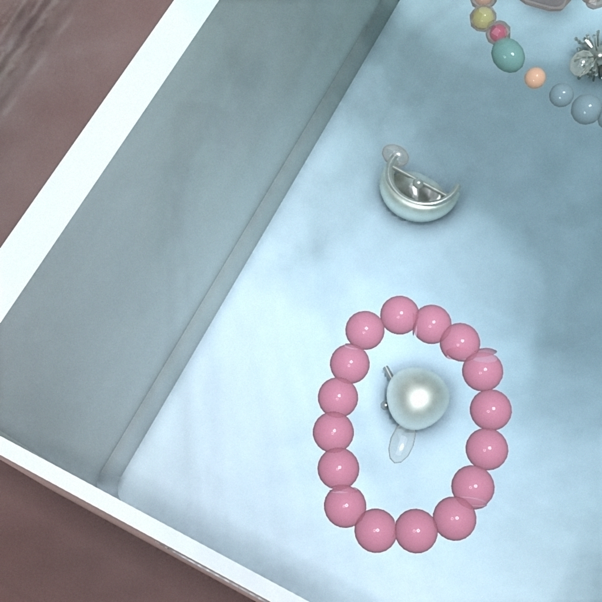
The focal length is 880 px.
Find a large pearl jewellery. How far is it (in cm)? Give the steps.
Pixel: (420, 397)
Opposite edges: (412, 447), (416, 367)
Size in pixels = sqrt((416 - 412)**2 + (447 - 367)**2) = 80 px
Physical size ~ 2.4 cm
Depth = focal length * physical size / size in pixels = 880 * 2.4 / 80 = 26.4 cm
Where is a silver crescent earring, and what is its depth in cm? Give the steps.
Pixel: (411, 201)
Opposite edges: (382, 170), (447, 212)
Size in pixels = sqrt((447 - 382)**2 + (212 - 170)**2) = 77 px
Physical size ~ 2.6 cm
Depth = focal length * physical size / size in pixels = 880 * 2.6 / 77 = 29.7 cm
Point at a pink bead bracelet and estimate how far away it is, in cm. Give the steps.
Pixel: (452, 344)
Opposite edges: (395, 540), (430, 304)
Size in pixels = sqrt((430 - 395)**2 + (540 - 304)**2) = 239 px
Physical size ~ 7.1 cm
Depth = focal length * physical size / size in pixels = 880 * 7.1 / 239 = 26.1 cm
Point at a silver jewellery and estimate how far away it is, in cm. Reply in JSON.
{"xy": [591, 59], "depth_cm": 30.5}
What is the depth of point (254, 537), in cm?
25.7
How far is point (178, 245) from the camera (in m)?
0.251
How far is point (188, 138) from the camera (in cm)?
23.2
